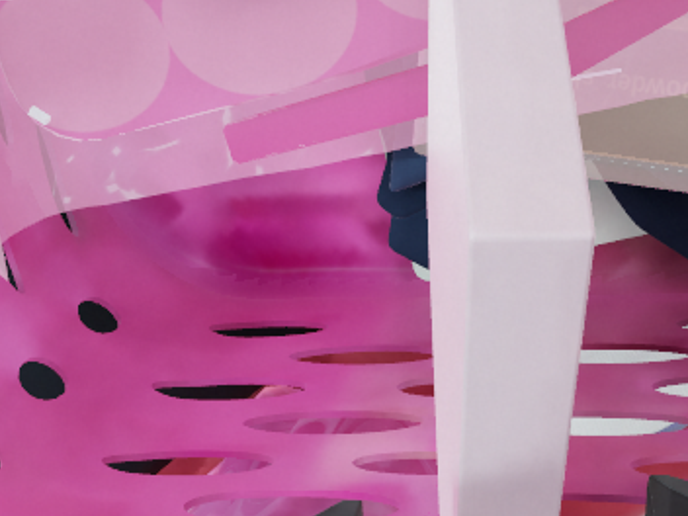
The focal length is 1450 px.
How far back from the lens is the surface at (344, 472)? 286mm
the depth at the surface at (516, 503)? 178mm
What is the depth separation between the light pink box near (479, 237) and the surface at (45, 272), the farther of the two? 191mm
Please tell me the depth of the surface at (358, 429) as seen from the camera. 380mm
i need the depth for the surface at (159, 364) 335mm
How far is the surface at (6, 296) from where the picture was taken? 324mm
